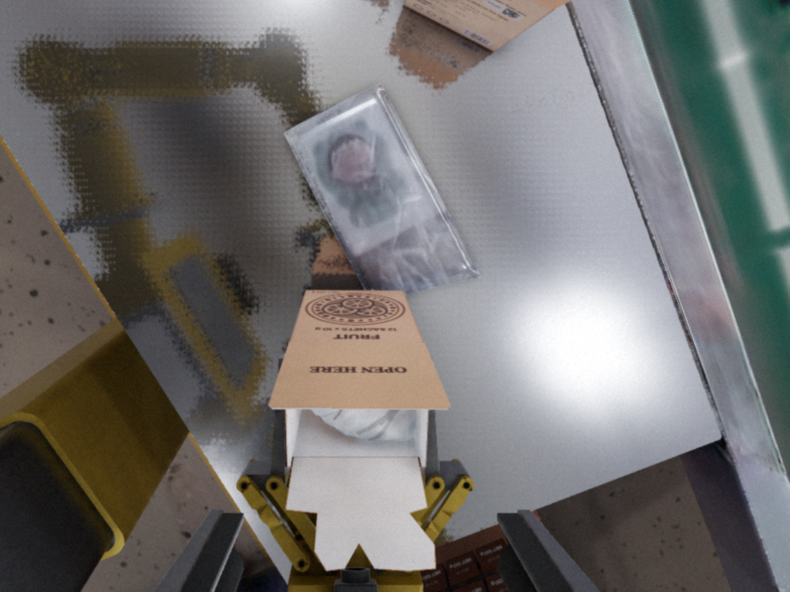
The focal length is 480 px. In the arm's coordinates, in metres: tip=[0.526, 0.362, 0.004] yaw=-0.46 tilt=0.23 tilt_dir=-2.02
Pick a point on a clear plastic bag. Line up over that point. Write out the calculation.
Clear plastic bag: at (356, 191)
Going straight down, the gripper lands at: (362, 401)
Offset right in the image: about -0.001 m
Offset up in the image: about 0.111 m
Image right, in the arm's axes = (cos(yaw), sin(yaw)) = (cos(-0.46), sin(-0.46)) = (0.896, -0.444)
Image up, in the arm's axes = (-sin(yaw), cos(yaw)) = (0.444, 0.896)
Move = offset right * image right + offset up * image up = -0.001 * (0.896, -0.444) + 0.111 * (0.444, 0.896) = (0.048, 0.100) m
New position = tip + move = (0.526, 0.362) + (0.048, 0.100) = (0.574, 0.462) m
Length of the move = sqrt(0.048^2 + 0.100^2) = 0.111 m
Lined up before moving (within 0.02 m)? 0.111 >= 0.02, so no
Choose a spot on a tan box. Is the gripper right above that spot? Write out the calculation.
Tan box: at (375, 402)
Going straight down, the gripper lands at: (362, 401)
Offset right in the image: about 0.003 m
Offset up in the image: about 0.041 m
Image right, in the arm's axes = (cos(yaw), sin(yaw)) = (cos(-0.46), sin(-0.46)) = (0.896, -0.444)
Image up, in the arm's axes = (-sin(yaw), cos(yaw)) = (0.444, 0.896)
Move = offset right * image right + offset up * image up = 0.003 * (0.896, -0.444) + 0.041 * (0.444, 0.896) = (0.021, 0.035) m
New position = tip + move = (0.526, 0.362) + (0.021, 0.035) = (0.547, 0.397) m
Length of the move = sqrt(0.021^2 + 0.035^2) = 0.041 m
Lined up (within 0.02 m)? 0.041 >= 0.02, so no
